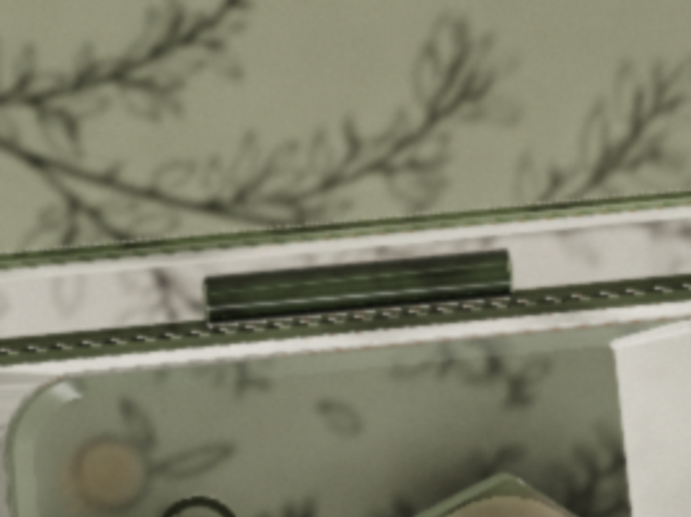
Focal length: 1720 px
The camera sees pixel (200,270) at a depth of 209 mm.
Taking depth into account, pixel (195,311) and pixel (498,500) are 44 mm apart.
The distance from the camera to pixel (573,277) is 208 mm.
